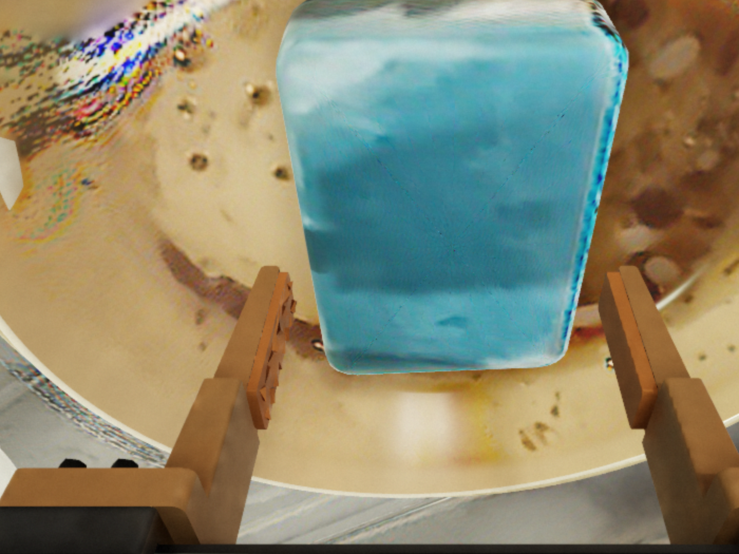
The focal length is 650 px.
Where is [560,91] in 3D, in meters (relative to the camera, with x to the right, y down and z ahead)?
(0.039, -0.038, 0.129)

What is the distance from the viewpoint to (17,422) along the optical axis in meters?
0.294

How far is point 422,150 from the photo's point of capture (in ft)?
0.460

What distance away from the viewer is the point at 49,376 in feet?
0.586

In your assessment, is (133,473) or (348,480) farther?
(348,480)

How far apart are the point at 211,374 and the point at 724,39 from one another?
173 mm

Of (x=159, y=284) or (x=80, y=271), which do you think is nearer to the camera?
(x=80, y=271)

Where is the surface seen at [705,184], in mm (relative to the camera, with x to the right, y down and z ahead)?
(96, -27, 177)

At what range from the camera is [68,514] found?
0.321ft

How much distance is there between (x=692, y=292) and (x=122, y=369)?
0.173 m

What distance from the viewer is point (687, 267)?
19.8 centimetres

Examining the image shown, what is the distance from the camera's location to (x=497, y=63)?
0.411 ft

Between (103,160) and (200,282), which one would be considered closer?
(103,160)

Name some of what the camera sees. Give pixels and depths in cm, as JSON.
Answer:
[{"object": "blue sponge", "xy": [381, 119], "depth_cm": 13.5}]

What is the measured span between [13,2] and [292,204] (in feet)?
0.272

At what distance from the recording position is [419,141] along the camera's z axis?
0.139m

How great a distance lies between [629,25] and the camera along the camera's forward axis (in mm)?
145

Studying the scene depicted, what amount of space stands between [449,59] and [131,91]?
0.081 metres
